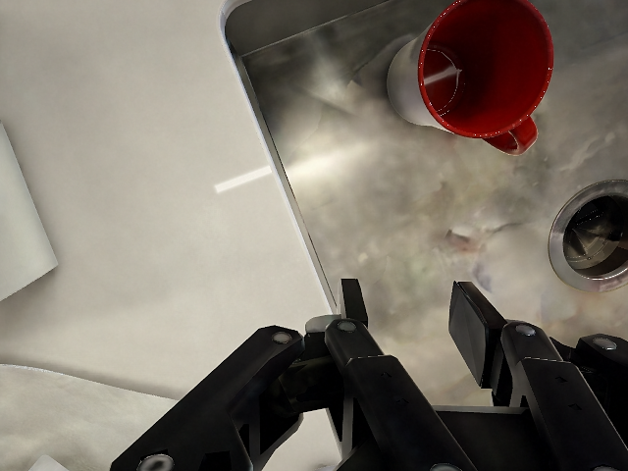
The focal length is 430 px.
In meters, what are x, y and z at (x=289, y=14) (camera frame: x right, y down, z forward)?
(-0.016, -0.146, 0.281)

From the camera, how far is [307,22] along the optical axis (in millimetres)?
326

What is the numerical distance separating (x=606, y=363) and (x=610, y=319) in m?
0.420

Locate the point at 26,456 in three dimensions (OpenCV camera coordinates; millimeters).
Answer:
(-168, 129, 249)

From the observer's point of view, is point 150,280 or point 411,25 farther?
point 411,25

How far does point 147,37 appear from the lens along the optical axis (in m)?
0.201

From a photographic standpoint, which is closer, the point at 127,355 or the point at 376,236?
the point at 127,355

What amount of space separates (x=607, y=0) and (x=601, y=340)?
1.284ft

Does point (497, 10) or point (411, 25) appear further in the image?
point (411, 25)

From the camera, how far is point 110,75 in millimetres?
204

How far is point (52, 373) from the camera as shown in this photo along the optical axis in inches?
9.13

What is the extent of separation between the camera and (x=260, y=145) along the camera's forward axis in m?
0.216

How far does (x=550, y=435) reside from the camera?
77 mm

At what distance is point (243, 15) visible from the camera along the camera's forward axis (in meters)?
0.243

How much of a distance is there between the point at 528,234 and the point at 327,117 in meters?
0.231

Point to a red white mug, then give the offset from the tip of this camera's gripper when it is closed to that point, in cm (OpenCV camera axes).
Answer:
(491,94), offset (10.3, -13.5, 16.3)

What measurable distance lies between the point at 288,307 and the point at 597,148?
355 mm

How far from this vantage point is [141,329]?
23.5cm
